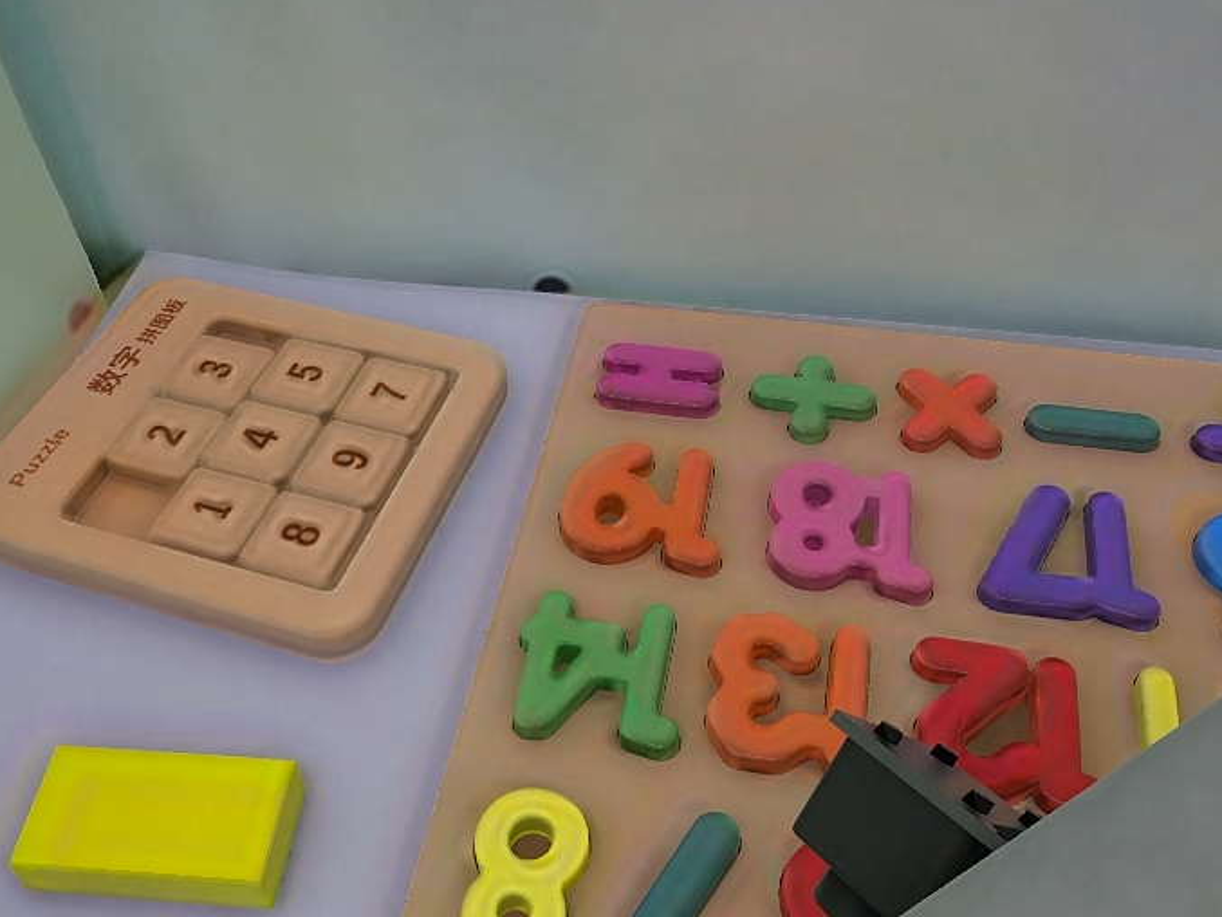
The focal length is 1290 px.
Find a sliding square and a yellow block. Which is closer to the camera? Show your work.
Sliding square: at (210, 379), depth ≈ 40.5 cm
Yellow block: at (80, 827), depth ≈ 29.9 cm
Depths: 29.9 < 40.5
Closer to the camera: yellow block
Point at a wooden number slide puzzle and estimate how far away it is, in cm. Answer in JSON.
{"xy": [22, 506], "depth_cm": 37.0}
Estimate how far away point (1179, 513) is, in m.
0.360
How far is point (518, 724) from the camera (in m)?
0.316
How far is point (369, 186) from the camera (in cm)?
44.2
